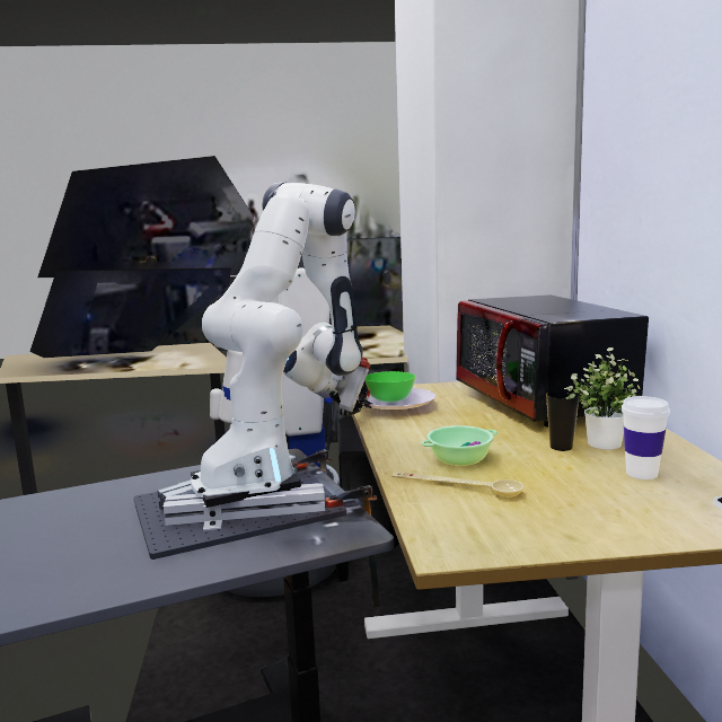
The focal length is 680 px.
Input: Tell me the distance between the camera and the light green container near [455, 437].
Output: approximately 5.6 ft
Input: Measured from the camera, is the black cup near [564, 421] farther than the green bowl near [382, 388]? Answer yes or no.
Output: no
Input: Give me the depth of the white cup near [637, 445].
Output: approximately 4.8 ft
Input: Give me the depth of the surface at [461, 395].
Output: approximately 7.2 ft
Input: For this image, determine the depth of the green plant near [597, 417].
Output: approximately 5.4 ft
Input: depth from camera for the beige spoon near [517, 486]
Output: approximately 4.7 ft
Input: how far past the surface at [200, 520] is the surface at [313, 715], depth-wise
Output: approximately 0.8 ft
